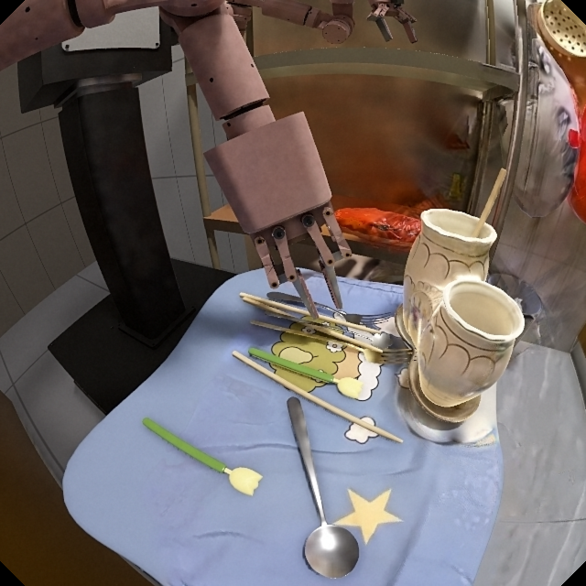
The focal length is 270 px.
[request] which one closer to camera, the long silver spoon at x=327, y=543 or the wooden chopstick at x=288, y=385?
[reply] The long silver spoon, I think.
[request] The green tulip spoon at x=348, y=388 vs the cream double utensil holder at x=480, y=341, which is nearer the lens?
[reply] The cream double utensil holder is closer.
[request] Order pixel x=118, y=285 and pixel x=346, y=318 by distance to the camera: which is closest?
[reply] Pixel x=346, y=318 is in front.
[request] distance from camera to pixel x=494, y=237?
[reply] Somewhere near 0.214 m.
